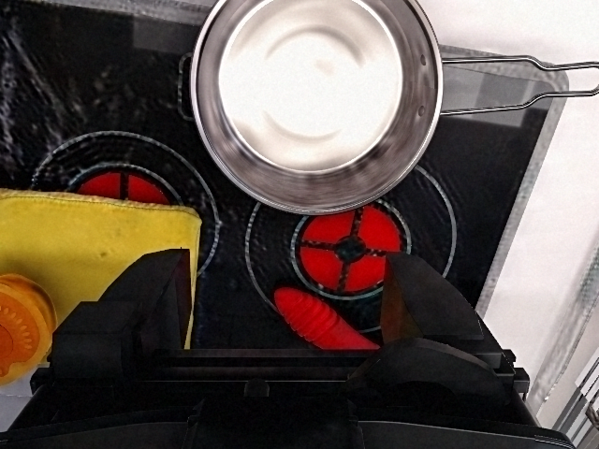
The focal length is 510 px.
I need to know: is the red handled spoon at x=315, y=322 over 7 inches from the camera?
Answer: yep
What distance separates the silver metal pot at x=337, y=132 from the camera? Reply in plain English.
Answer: It's 8.9 inches away.
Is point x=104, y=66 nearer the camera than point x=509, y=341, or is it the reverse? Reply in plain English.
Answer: Closer: point x=104, y=66
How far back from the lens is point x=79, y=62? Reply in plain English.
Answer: Depth: 8.4 inches.
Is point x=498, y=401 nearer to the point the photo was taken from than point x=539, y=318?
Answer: yep
